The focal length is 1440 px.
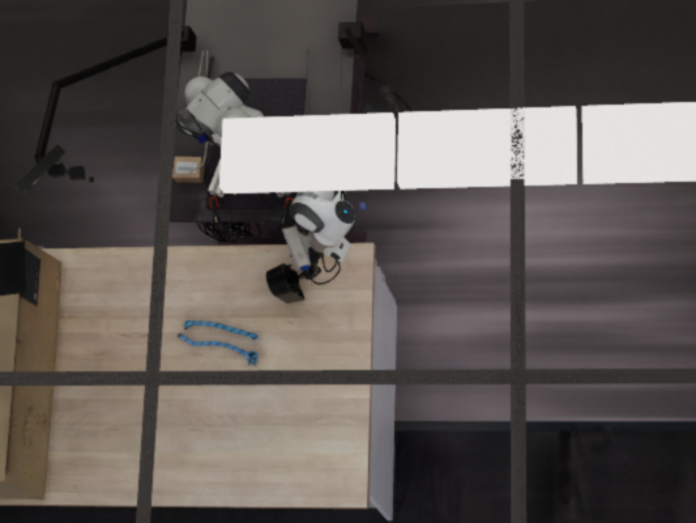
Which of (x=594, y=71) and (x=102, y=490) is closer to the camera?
(x=102, y=490)

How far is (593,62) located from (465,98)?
1.635ft

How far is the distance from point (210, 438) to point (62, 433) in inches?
18.88

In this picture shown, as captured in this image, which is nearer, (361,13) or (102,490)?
(102,490)

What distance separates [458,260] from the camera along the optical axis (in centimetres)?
532.0

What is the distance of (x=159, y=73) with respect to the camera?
18.799 feet

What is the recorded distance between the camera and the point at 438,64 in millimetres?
5541

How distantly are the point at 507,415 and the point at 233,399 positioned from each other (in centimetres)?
116.6

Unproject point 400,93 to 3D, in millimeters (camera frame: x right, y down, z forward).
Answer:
(200, -644, 5536)

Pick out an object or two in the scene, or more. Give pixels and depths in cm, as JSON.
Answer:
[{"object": "small carton", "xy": [182, 169], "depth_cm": 475.8}, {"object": "blue rope", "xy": [253, 356], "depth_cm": 443.2}, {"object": "black bin", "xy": [287, 280], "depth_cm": 450.3}]

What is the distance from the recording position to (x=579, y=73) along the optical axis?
5436 mm

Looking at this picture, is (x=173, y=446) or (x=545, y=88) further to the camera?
(x=545, y=88)

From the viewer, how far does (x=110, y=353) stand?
178.73 inches

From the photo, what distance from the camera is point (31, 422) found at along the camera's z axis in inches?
171.69

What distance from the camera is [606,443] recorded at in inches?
198.95

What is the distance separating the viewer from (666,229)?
5221 mm

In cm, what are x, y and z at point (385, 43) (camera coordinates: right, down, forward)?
(14.7, -84.4, 560.1)

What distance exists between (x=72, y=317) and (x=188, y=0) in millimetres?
1193
